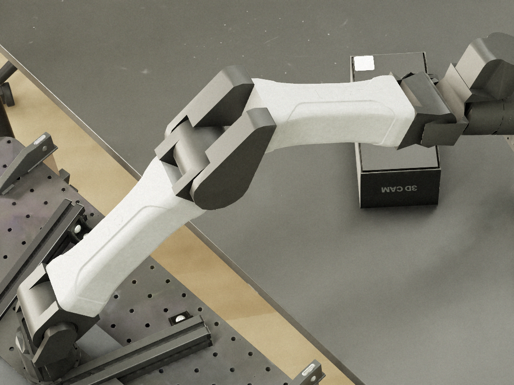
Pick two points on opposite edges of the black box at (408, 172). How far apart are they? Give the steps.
Physical size ≈ 10.4 cm
Opposite edges: (357, 175), (441, 171)
Size in pixels = √((441 − 357)² + (175 − 171)²) = 84 px
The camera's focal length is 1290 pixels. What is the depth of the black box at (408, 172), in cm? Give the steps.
Depth = focal length × physical size / size in pixels = 1290 × 10.4 / 84 = 159.7 cm
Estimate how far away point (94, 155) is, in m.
2.70
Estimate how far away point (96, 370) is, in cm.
152.1
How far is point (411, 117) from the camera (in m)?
1.38
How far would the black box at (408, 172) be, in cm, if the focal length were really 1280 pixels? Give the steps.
Depth = focal length × physical size / size in pixels = 1280 × 10.4 / 84 = 158.5 cm
